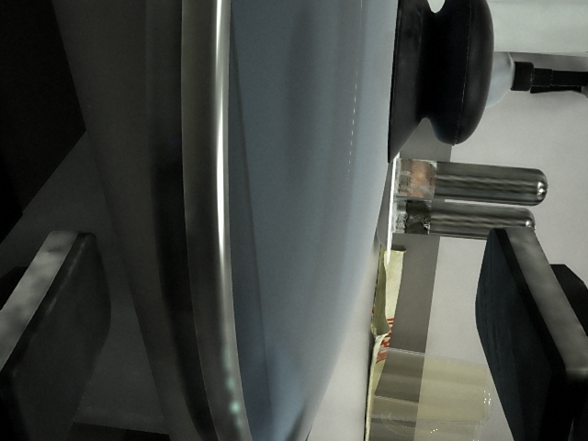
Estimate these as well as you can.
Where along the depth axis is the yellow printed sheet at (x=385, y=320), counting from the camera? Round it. Approx. 103 cm
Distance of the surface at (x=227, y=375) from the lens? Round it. Approx. 11 cm
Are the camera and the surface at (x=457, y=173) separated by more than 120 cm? No
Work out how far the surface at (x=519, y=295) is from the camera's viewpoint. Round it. Approx. 10 cm
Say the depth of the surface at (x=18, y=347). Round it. Approx. 9 cm
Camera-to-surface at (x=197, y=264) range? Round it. Approx. 10 cm
